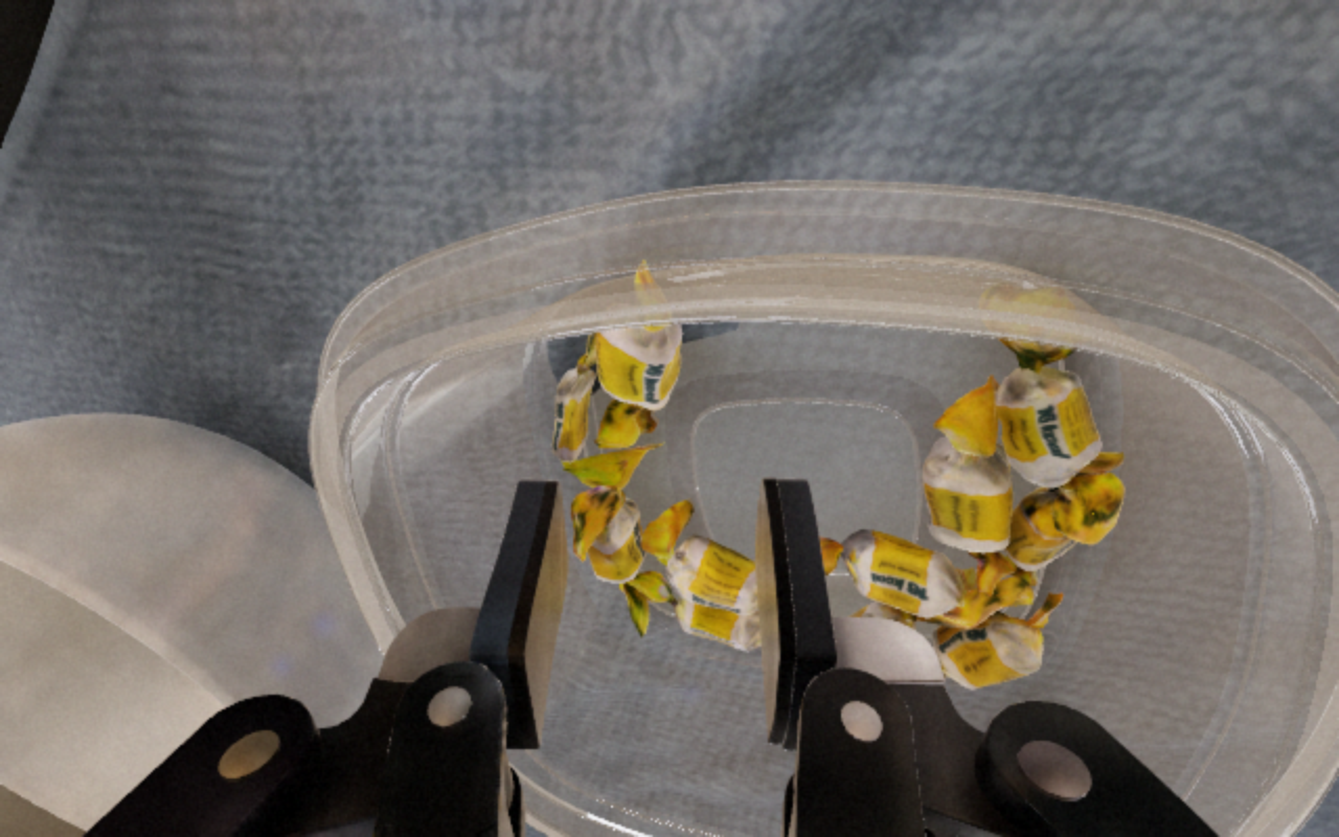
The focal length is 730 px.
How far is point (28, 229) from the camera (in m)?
0.202
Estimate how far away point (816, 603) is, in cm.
9.6
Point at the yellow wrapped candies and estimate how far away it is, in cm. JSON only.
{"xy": [990, 649], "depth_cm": 17.8}
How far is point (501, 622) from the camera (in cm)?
9.2
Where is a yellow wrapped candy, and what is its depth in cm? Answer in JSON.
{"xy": [630, 352], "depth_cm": 15.2}
